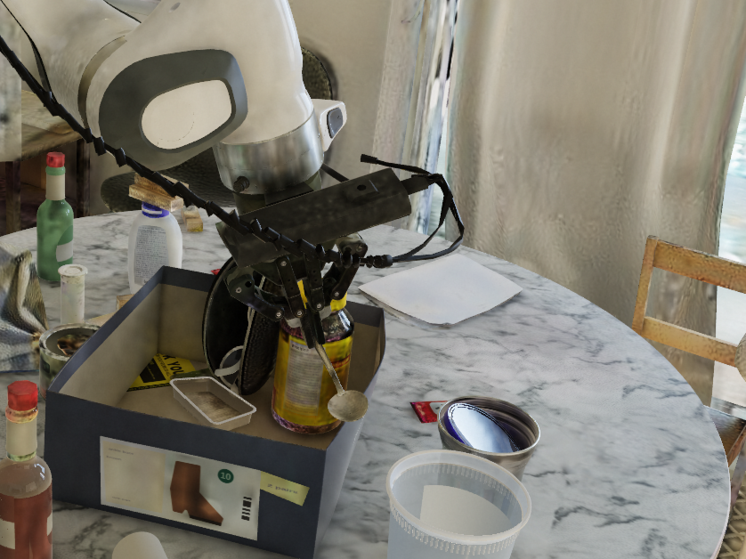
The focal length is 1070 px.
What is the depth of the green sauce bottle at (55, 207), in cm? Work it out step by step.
Actual size ≈ 15.9 cm
Edges: (55, 167), (55, 281)
Size in the image = 281 − 167 = 114 px
Distance = focal length × actual size / size in the image = 1070 × 15.9 / 114 = 149.2 cm
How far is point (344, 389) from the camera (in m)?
1.163
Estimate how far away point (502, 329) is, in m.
1.445
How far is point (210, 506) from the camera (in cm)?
97.8
